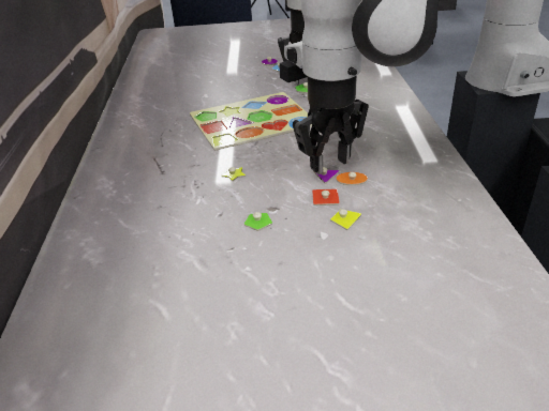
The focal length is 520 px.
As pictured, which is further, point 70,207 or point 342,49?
point 70,207

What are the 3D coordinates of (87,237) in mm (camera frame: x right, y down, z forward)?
(-286, 48, 791)

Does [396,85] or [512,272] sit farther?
[396,85]

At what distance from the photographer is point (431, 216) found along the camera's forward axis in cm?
78.9

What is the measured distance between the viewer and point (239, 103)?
1.148 m

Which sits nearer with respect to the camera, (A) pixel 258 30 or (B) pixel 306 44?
(B) pixel 306 44

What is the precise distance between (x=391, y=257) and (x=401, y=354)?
166 mm

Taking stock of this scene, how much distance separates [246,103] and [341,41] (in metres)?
0.457

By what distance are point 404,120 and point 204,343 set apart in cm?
65.5

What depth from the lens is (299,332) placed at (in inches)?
24.36

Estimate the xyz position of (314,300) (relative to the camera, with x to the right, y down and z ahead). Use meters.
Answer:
(0.051, 0.121, 0.660)

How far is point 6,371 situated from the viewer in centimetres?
59.3

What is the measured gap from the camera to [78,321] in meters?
0.651

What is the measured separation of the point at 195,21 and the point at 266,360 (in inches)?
71.51

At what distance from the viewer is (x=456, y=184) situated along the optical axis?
856 mm

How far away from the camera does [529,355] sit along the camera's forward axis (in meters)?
0.575

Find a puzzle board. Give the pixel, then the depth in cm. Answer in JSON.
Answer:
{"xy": [256, 119], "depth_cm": 108.7}

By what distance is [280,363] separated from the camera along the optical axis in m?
0.584
